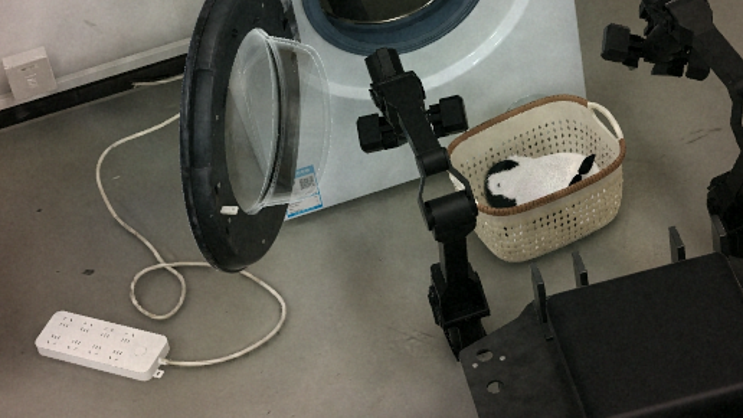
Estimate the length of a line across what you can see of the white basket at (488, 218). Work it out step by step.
Physical size ≈ 26.3 cm
Opposite edges: (518, 106), (572, 241)
Size in the image = √((572 - 518)² + (241 - 106)²) = 145 px
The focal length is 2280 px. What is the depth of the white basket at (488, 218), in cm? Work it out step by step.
Depth = focal length × physical size / size in the image = 2280 × 26.3 / 145 = 413.5 cm
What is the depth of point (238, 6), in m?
3.542
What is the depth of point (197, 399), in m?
3.861
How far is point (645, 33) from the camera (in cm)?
385.4
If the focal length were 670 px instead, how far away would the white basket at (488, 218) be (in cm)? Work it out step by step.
Depth = focal length × physical size / size in the image = 670 × 26.3 / 145 = 121.5 cm
